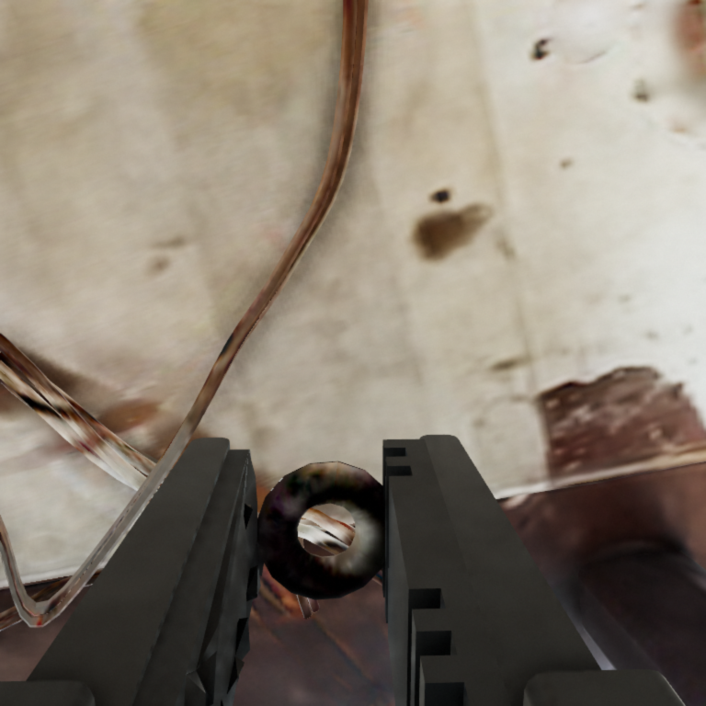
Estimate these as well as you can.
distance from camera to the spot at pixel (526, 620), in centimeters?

approx. 4.0 cm

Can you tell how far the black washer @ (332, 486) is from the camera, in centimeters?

approx. 6.4 cm

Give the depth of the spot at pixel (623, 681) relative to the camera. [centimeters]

approx. 2.8 cm

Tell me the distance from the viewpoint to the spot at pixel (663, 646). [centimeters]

approx. 14.5 cm

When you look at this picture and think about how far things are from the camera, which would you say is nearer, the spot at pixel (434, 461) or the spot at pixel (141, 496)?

the spot at pixel (434, 461)

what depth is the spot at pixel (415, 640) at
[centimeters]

approx. 3.9 cm

